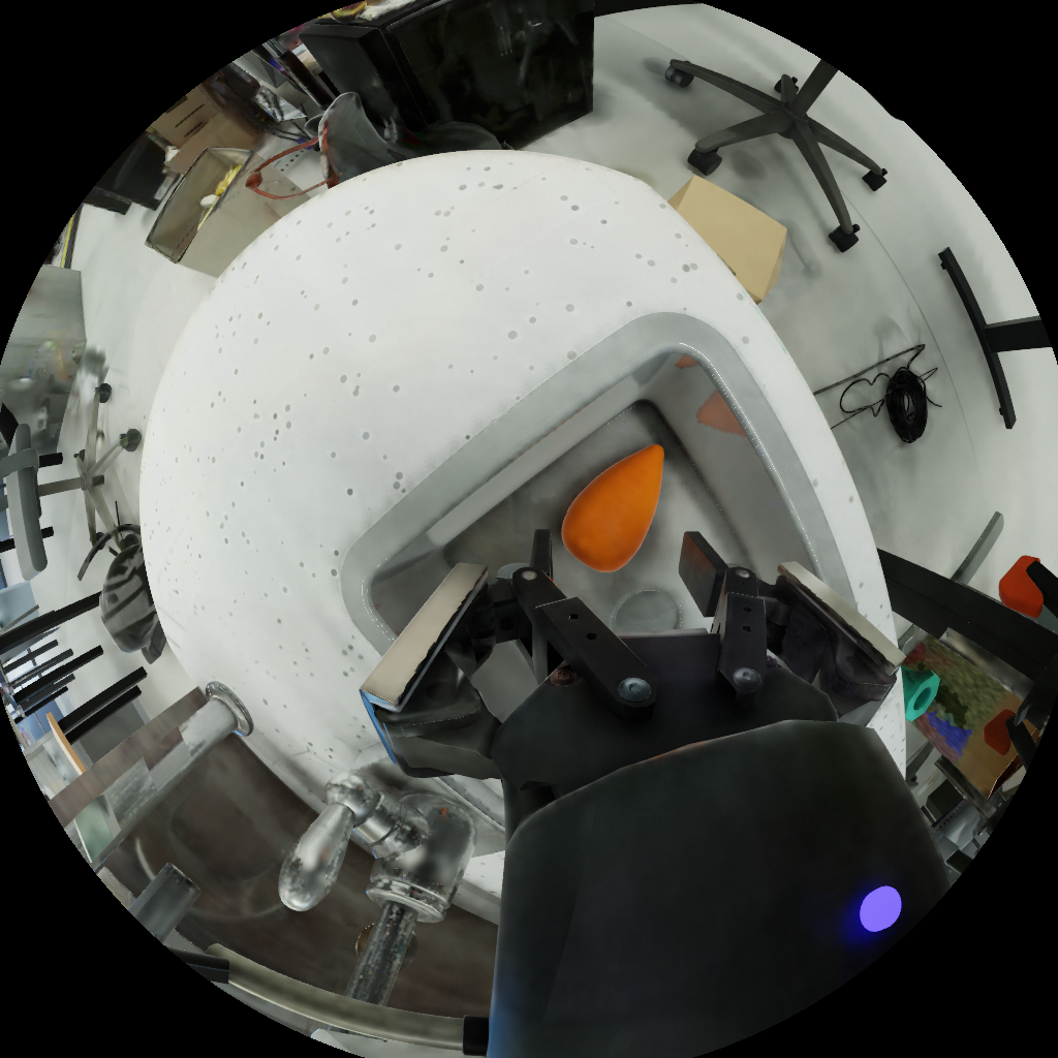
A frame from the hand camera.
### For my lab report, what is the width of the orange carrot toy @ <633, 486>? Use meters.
0.035 meters

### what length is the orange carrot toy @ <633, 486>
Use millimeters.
63 millimeters

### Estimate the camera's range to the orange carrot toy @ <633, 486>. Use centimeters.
16.8 centimeters

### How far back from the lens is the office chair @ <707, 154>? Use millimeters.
450 millimeters

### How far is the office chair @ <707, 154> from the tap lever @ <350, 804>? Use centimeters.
104.4 centimeters

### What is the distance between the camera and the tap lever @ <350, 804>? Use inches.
4.6 inches

